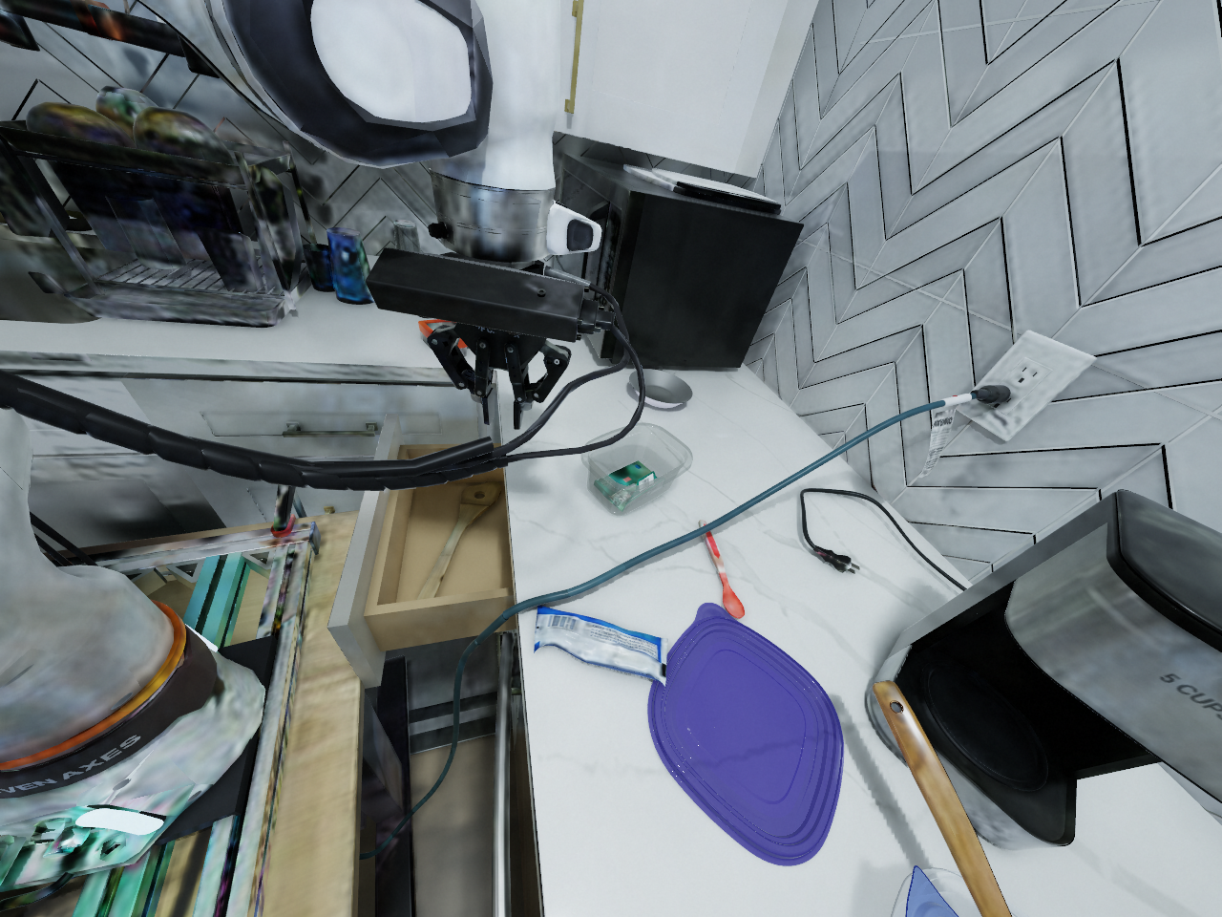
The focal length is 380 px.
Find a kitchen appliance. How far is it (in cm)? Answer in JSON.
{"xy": [283, 276], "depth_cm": 69.9}
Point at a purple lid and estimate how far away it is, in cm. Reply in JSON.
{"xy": [726, 679], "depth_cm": 37.8}
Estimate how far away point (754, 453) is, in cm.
69.9
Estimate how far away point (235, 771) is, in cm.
37.0
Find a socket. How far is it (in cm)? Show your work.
Pixel: (1041, 383)
Edge pixels: (1001, 358), (1047, 404)
Apparent size = sqrt((1047 - 1001)^2 + (404 - 358)^2) = 65 px
Physical size: about 7.9 cm
Distance from the camera = focal length * physical size / apparent size = 380 * 7.9 / 65 = 46.2 cm
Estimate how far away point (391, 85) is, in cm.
18.0
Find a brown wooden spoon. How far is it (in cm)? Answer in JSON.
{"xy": [965, 854], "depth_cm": 26.1}
